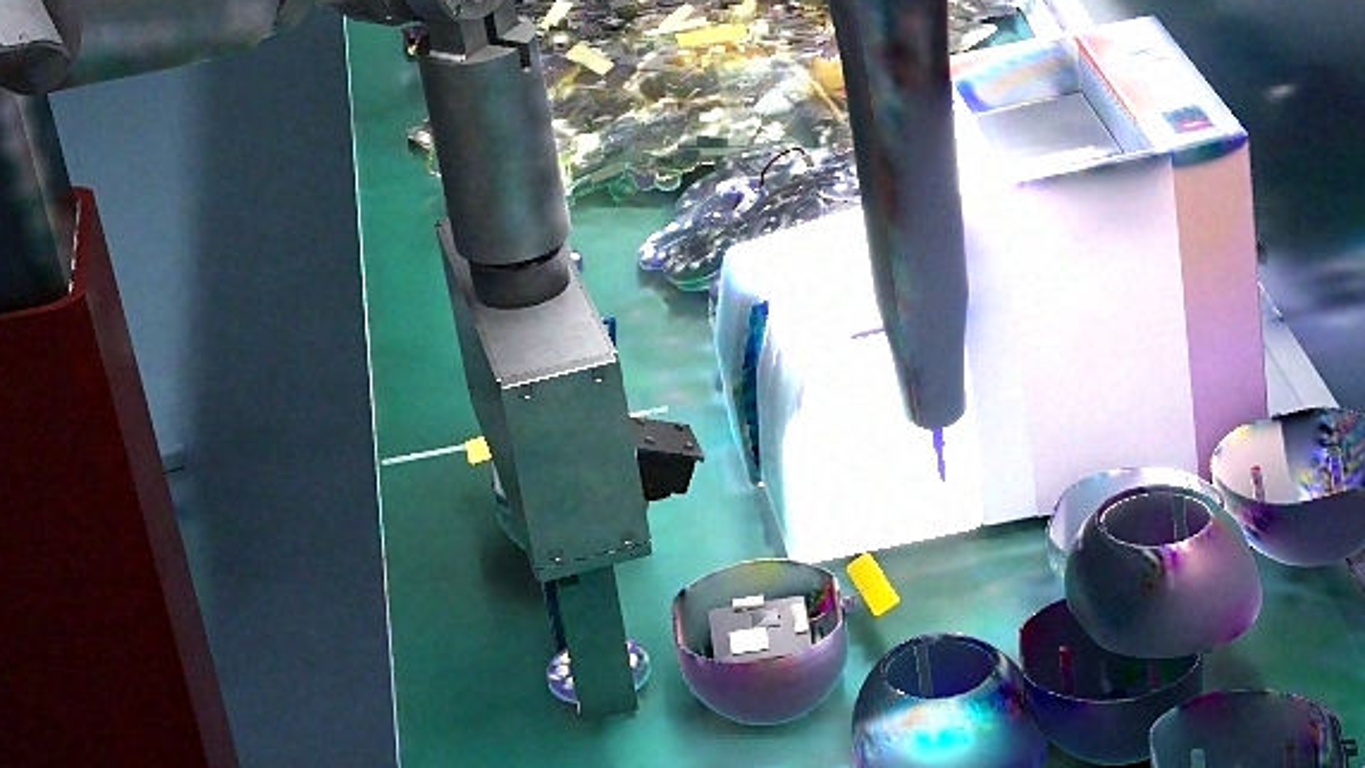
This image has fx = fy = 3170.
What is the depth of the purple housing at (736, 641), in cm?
128.3
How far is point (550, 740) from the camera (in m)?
1.228
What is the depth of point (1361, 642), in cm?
120.0
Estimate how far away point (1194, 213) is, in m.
1.248
